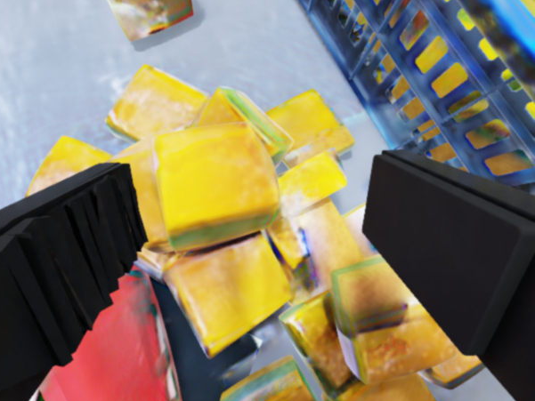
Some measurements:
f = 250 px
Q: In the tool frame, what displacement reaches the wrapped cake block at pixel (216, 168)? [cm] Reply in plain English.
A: Measured from the fingertips in the end effector's frame, the wrapped cake block at pixel (216, 168) lies 2.0 cm to the left, 1.1 cm down and 7.7 cm forward.
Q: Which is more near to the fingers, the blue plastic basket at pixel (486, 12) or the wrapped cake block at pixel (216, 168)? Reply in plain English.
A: Of the blue plastic basket at pixel (486, 12) and the wrapped cake block at pixel (216, 168), the one closer to the gripper's fingertips is the wrapped cake block.
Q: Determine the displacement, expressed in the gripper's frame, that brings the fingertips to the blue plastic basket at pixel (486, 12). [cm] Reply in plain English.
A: The hand-frame displacement from the fingertips to the blue plastic basket at pixel (486, 12) is 13.3 cm to the right, 7.3 cm up and 9.6 cm forward.
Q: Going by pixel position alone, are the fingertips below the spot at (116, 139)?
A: Yes.
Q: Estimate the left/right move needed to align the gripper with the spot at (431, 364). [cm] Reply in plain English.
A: The horizontal offset in the image from the tool tip to the spot at (431, 364) is 12.9 cm to the right.
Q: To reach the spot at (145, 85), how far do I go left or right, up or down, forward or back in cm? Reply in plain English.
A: Your fingertips get to the spot at (145, 85) if you move the hand 9.8 cm to the left, 3.7 cm up and 19.4 cm forward.
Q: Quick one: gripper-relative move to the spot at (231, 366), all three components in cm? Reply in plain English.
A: Relative to the jaws and in their own frame, the spot at (231, 366) is 1.7 cm to the left, 19.7 cm down and 7.4 cm forward.
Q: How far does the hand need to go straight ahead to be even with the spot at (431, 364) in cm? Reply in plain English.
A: The spot at (431, 364) lies ahead of the gripper tips, along the gripper axis, by 4.0 cm.
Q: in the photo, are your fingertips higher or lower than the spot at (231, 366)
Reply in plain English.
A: The fingertips are higher in the photo.
